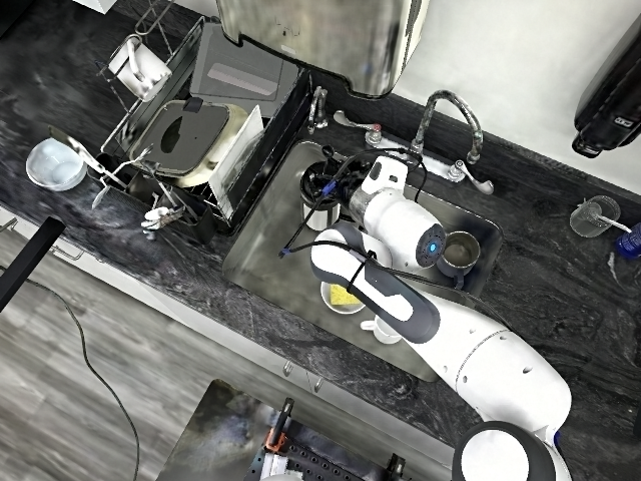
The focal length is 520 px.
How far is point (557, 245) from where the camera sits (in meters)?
1.150

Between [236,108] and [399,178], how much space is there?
1.392 ft

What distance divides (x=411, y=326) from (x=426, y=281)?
0.066 meters

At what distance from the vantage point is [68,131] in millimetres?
1264

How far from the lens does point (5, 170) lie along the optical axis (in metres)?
1.226

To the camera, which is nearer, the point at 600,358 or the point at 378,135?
the point at 600,358

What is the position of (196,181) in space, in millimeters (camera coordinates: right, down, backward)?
(-253, -120, -1062)

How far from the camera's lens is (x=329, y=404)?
1.869 meters

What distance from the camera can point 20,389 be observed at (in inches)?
74.61

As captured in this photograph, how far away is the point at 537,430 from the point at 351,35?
0.593 meters

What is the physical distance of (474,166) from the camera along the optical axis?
122.1 centimetres

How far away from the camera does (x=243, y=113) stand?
111.8 centimetres

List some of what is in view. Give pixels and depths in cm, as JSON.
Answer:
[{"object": "faucet handle", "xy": [486, 188], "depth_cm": 110.4}]

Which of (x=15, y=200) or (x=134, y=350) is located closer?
(x=15, y=200)

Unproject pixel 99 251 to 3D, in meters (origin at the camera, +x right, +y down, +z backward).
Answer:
(-0.489, 0.023, -1.152)

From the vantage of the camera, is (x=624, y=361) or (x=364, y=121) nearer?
(x=624, y=361)

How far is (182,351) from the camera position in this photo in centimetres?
194.1

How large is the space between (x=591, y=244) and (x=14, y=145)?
1359 mm
